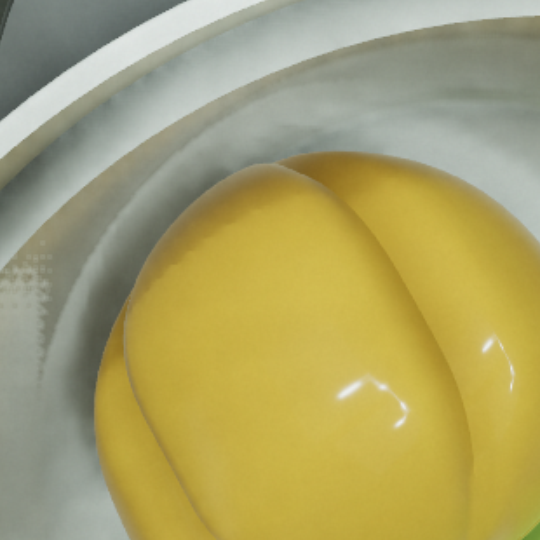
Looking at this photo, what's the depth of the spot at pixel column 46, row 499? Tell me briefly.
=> About 4.3 inches from the camera.
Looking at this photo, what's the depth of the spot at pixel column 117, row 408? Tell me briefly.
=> About 3.1 inches from the camera.
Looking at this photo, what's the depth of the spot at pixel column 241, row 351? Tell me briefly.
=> About 2.6 inches from the camera.
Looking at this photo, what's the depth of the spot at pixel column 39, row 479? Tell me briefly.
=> About 4.2 inches from the camera.
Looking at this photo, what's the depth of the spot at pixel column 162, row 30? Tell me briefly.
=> About 2.1 inches from the camera.
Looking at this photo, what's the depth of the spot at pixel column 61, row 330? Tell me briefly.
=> About 4.1 inches from the camera.
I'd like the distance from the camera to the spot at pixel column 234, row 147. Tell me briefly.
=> It's 4.1 inches away.
